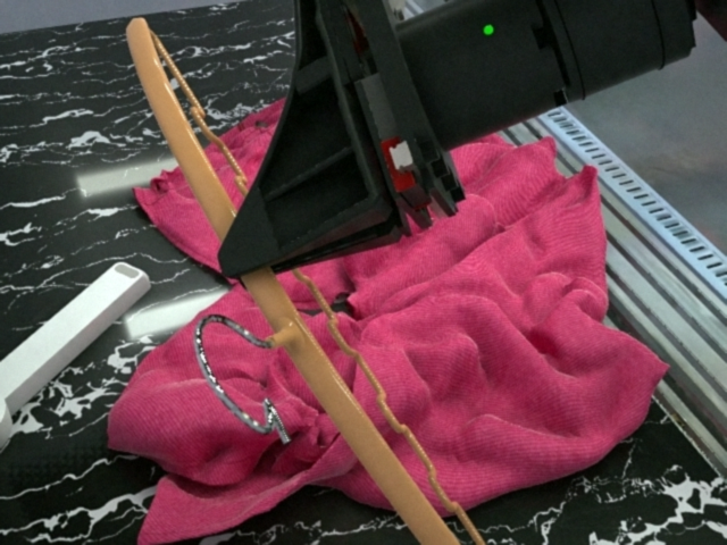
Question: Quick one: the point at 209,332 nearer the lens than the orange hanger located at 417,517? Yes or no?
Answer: no

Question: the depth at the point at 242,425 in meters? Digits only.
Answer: 0.592

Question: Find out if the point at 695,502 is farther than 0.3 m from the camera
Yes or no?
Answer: yes

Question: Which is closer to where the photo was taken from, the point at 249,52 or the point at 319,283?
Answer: point at 319,283

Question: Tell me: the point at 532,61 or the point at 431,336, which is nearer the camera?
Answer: point at 532,61

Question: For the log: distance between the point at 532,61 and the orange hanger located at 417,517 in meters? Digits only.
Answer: 0.188

